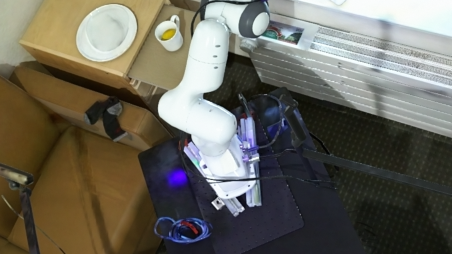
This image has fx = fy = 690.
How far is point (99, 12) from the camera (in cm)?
283.6
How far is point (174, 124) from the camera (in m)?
2.03
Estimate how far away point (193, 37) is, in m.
1.91
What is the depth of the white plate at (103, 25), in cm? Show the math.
True size: about 26.3 cm
Edges: (83, 55), (129, 10)
Size in pixels = sqrt((129 - 83)^2 + (55 - 10)^2) = 64 px
Depth = focal length * true size / size in pixels = 690 * 26.3 / 64 = 283.5 cm
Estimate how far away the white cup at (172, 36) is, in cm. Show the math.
True size: about 11.9 cm
Edges: (163, 21), (179, 47)
Size in pixels = sqrt((179 - 163)^2 + (47 - 21)^2) = 31 px
Depth = focal length * true size / size in pixels = 690 * 11.9 / 31 = 264.9 cm
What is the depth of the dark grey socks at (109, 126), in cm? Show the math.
True size: about 17.7 cm
Edges: (97, 101), (117, 141)
Size in pixels = sqrt((117 - 97)^2 + (141 - 101)^2) = 45 px
Depth = focal length * true size / size in pixels = 690 * 17.7 / 45 = 271.4 cm
